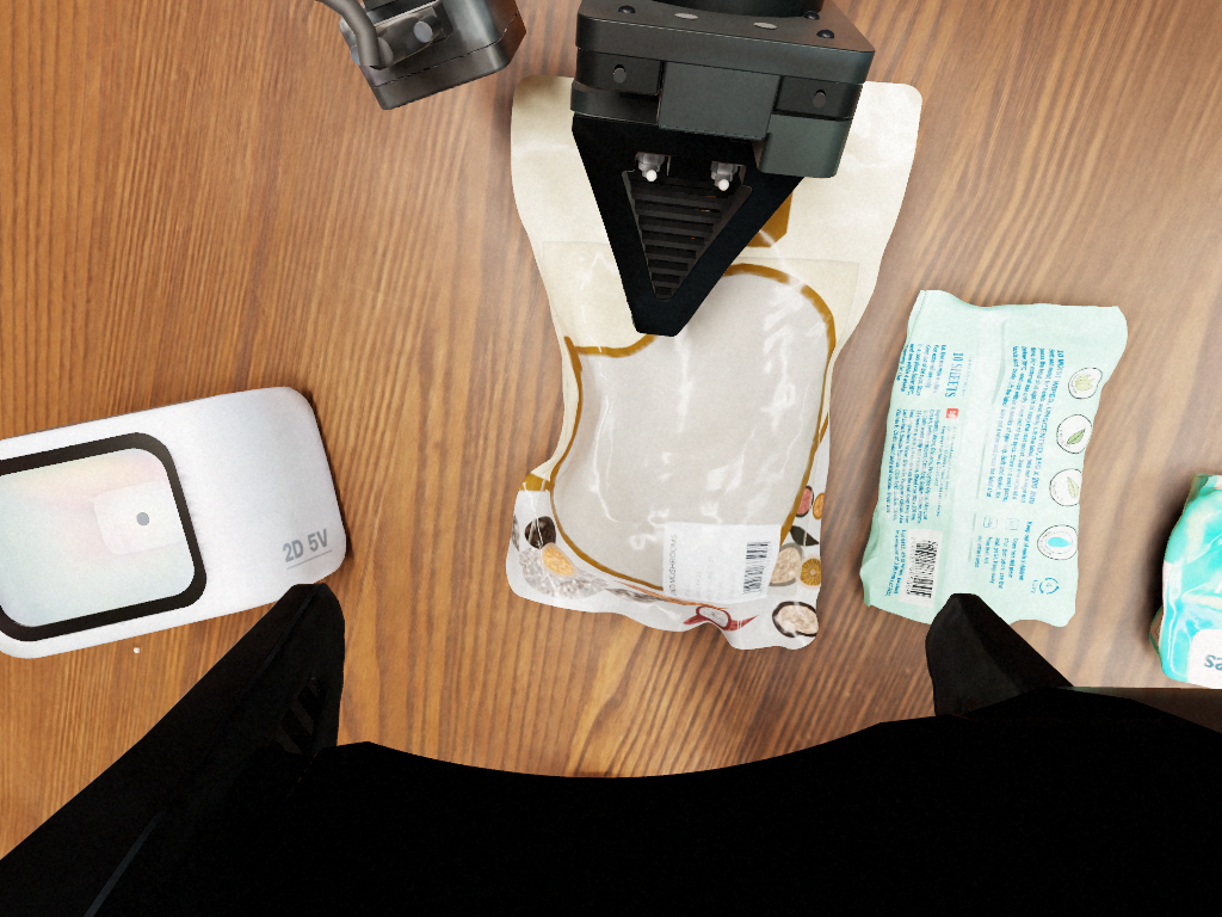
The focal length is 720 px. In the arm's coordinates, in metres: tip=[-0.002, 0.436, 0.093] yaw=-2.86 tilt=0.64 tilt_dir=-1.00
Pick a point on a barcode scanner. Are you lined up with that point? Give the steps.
Barcode scanner: at (196, 539)
Going straight down, the gripper lands at: (712, 445)
Error right in the image ≈ -0.203 m
Error up in the image ≈ -0.041 m
Image right, in the arm's axes = (cos(yaw), sin(yaw)) = (cos(-2.86), sin(-2.86)) = (-0.961, -0.278)
Image up, in the arm's axes = (-sin(yaw), cos(yaw)) = (0.278, -0.961)
Move = error right * image right + error up * image up = -0.203 * (-0.961, -0.278) + (-0.041) * (0.278, -0.961) = (0.184, 0.096) m
Target = tip + move = (-0.002, 0.436) + (0.184, 0.096) = (0.182, 0.532) m
Distance to move = sqrt(0.184^2 + 0.096^2) = 0.208 m
Lined up (within 0.02 m)? 0.208 >= 0.02, so no
